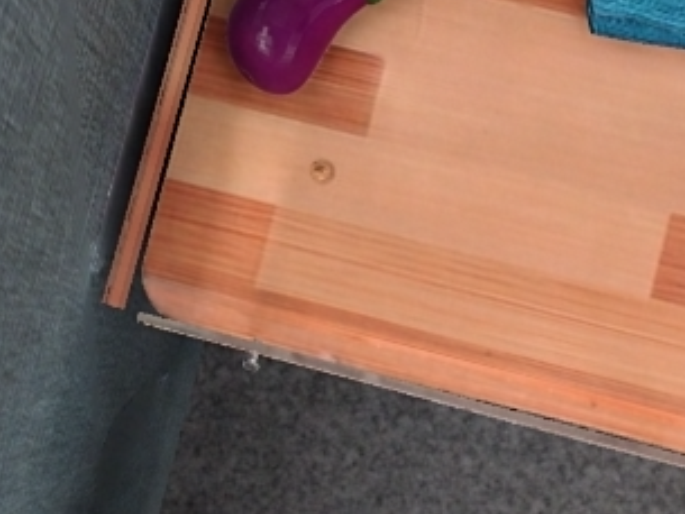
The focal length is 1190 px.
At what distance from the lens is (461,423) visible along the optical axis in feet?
3.344

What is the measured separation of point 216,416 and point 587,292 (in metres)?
0.627

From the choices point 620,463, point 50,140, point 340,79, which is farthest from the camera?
point 620,463

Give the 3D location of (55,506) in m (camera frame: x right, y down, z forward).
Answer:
(-0.123, 0.107, 0.497)

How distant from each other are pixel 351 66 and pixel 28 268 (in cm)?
14.6

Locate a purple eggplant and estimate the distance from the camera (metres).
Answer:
(304,21), 0.410 metres

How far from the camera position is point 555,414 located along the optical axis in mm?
424

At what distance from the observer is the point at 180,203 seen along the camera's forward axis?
0.427 meters

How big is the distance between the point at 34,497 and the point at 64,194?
138 mm

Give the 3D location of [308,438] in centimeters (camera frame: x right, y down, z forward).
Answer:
(-2.9, 15.5, 101.3)

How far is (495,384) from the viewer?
424 mm

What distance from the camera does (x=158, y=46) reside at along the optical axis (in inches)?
18.55

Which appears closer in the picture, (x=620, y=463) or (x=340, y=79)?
(x=340, y=79)

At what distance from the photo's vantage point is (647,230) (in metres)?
0.431

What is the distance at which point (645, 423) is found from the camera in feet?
1.392

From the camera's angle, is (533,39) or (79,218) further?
(533,39)

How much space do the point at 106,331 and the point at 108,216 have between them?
7.7cm

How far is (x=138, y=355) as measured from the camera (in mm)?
633
